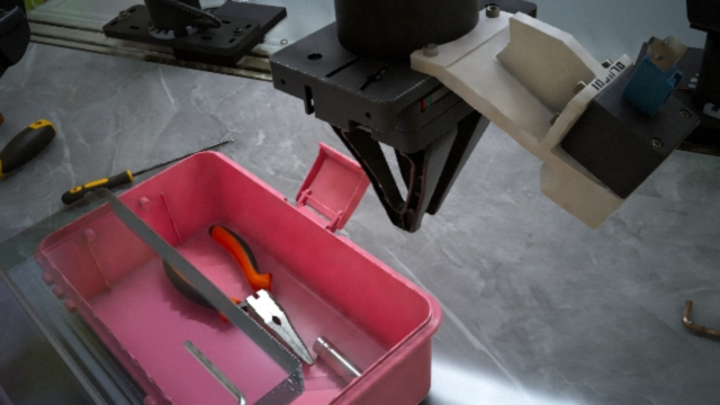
The distance from the camera to the metal cylinder at <340, 365> is 0.462m.
Of point <556, 273> and point <380, 371>, the one nearer the lens is point <380, 371>.
In this image, the depth of point <479, 269> is roughly 0.534m.
The distance from the camera to point <570, 316> comes out to 0.490m.
